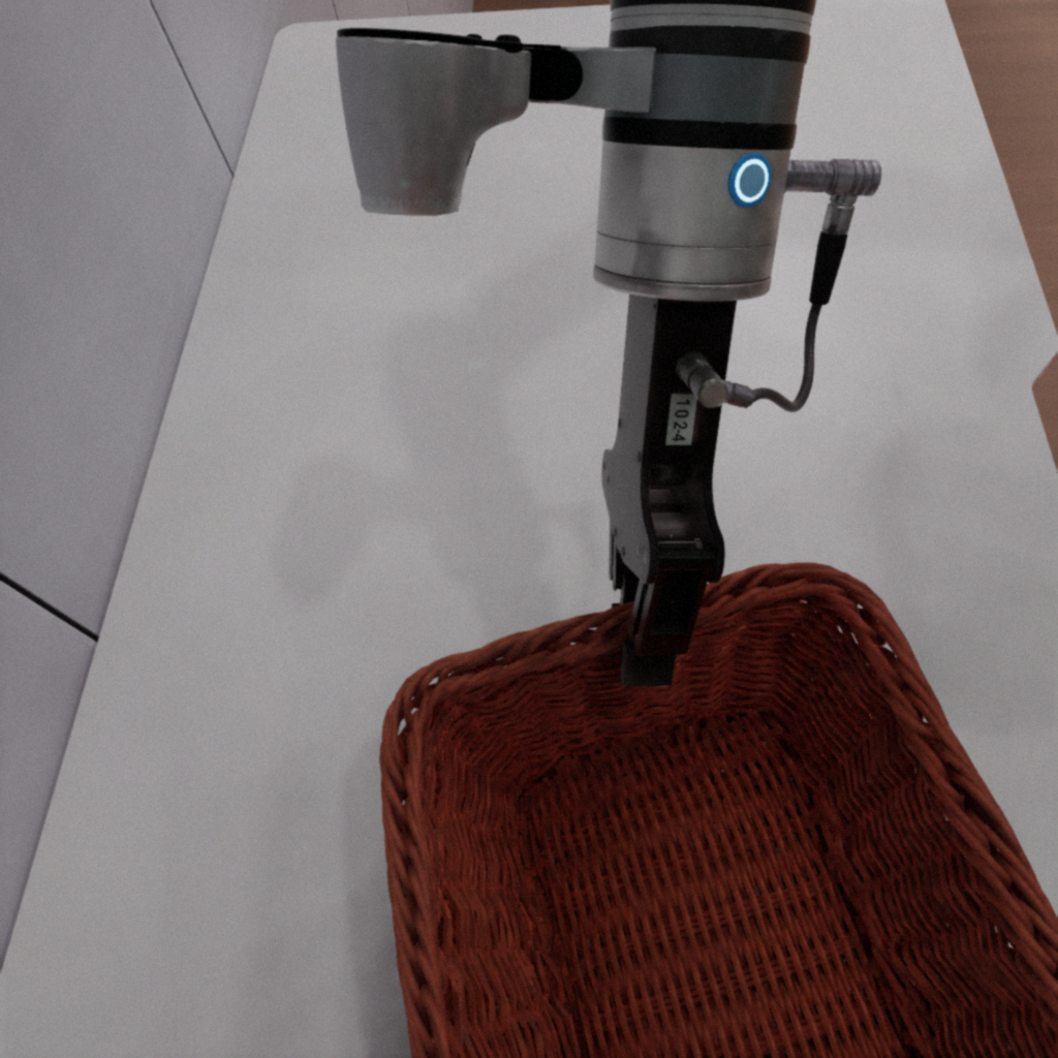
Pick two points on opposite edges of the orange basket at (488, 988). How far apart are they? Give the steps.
Physical size ≈ 21.8 cm
Edges: (382, 810), (1001, 810)
Size in the image = 1001 - 382 = 619 px
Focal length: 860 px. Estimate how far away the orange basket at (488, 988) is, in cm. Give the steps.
Distance from the camera = focal length × physical size / size in the image = 860 × 21.8 / 619 = 30.3 cm
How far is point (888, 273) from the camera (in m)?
0.596
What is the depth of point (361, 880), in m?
0.431
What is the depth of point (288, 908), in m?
0.428
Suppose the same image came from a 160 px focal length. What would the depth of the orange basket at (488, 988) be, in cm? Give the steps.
Distance from the camera = focal length × physical size / size in the image = 160 × 21.8 / 619 = 5.6 cm
